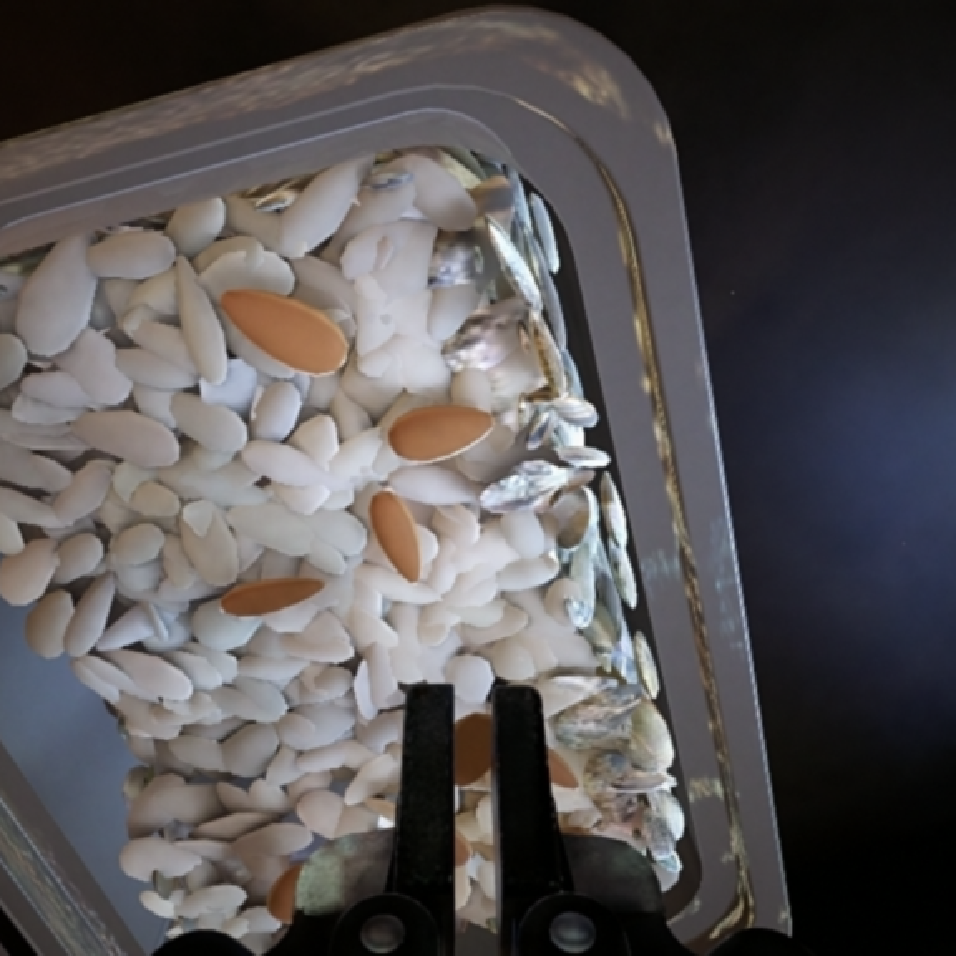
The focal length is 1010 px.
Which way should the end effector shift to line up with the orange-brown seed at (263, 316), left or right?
left
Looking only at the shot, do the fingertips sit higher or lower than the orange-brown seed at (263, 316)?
lower
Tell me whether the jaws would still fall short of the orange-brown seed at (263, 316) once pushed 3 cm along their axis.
no
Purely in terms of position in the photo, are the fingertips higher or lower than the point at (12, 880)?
higher
